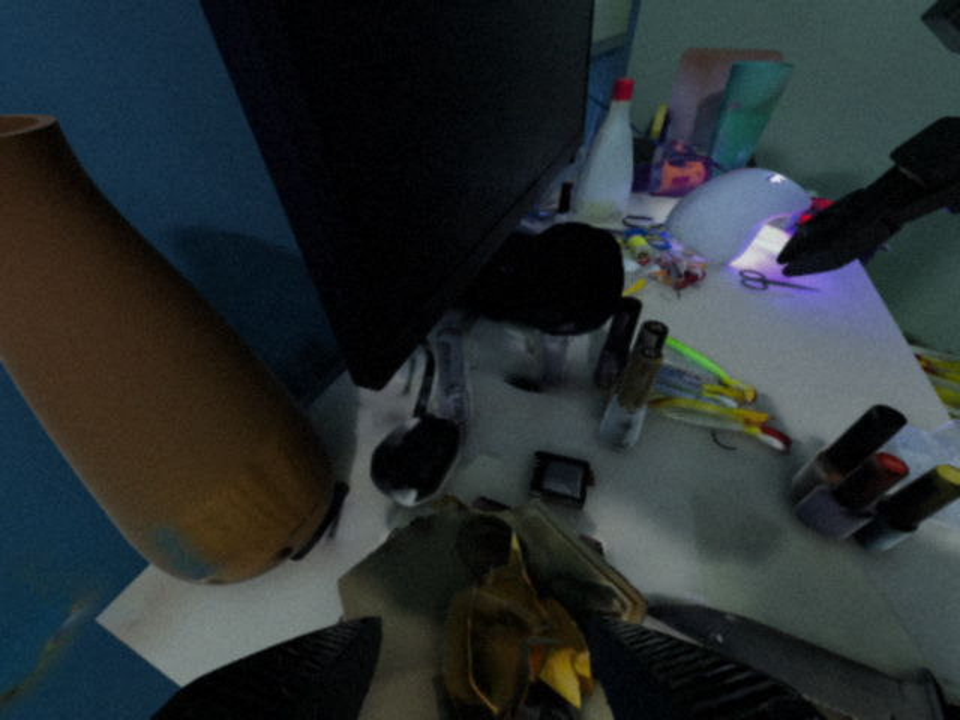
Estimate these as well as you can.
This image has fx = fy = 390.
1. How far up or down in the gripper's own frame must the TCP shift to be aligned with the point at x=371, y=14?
9.6 in up.
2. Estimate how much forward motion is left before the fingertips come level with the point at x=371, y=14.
0.7 in.
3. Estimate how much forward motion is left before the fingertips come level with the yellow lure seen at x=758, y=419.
7.2 in.
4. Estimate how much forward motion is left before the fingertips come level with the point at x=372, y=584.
1.7 in.
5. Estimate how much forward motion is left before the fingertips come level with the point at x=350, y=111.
0.9 in.
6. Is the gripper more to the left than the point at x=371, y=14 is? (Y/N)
N.
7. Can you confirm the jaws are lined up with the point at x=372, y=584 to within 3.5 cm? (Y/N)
N.
